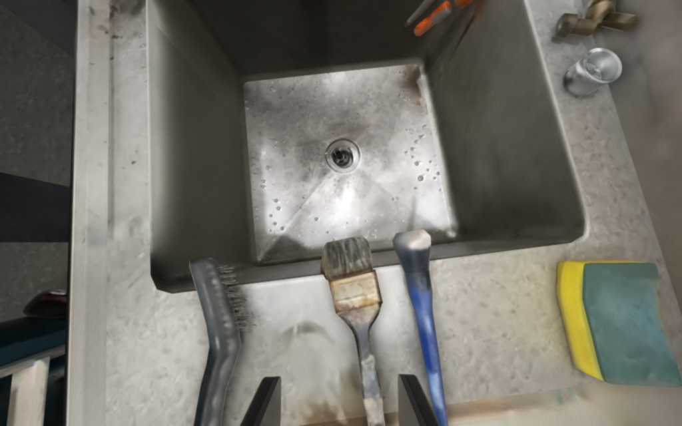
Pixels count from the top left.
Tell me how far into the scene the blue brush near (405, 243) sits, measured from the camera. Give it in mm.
About 228 millimeters

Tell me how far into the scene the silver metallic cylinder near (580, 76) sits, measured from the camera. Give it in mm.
About 265 millimeters

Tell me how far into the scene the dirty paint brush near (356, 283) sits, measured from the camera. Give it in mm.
About 238 millimeters

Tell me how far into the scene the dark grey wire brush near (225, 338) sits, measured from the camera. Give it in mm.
About 229 millimeters

